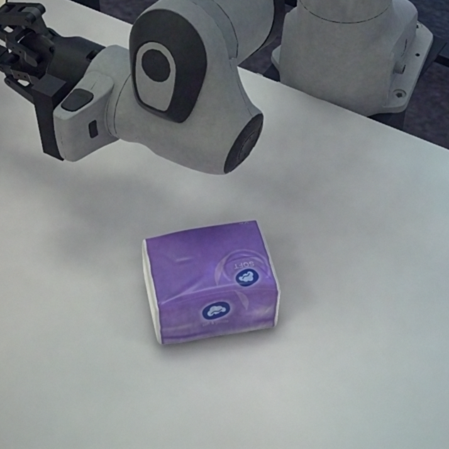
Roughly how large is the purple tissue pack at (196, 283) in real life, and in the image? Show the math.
True span ~ 12.8 cm
Edge pixels: (147, 292), (274, 270)
Apparent span = sqrt((274 - 147)**2 + (292 - 270)**2) = 129 px
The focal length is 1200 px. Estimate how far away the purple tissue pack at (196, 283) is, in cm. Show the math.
Depth = focal length * true span / apparent span = 1200 * 12.8 / 129 = 119.1 cm
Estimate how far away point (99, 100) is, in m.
1.179
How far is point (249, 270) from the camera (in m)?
1.187
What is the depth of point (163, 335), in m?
1.194
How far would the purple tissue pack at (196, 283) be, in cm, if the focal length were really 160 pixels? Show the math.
Depth = focal length * true span / apparent span = 160 * 12.8 / 129 = 15.9 cm
